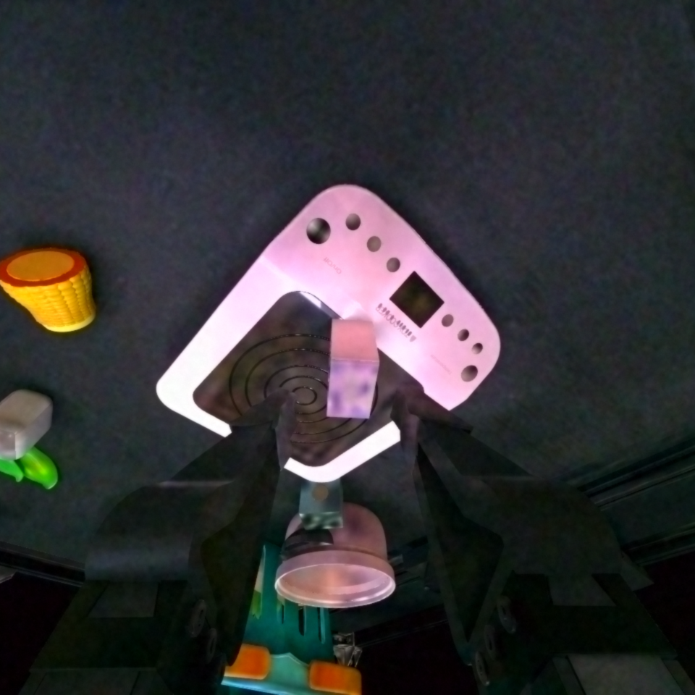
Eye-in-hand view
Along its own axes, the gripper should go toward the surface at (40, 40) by 0.128 meters to the left and 0.137 meters up.
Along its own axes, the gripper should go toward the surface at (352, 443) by 0.007 meters to the right and 0.084 meters down.
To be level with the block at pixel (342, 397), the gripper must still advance 0.016 meters.
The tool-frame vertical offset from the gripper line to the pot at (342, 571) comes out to 0.315 meters down.
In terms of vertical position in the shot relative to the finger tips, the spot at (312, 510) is further down.
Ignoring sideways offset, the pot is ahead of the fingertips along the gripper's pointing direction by 0.110 meters.
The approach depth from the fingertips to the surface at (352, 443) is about 0.067 meters.
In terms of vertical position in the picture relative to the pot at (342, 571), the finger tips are further up.
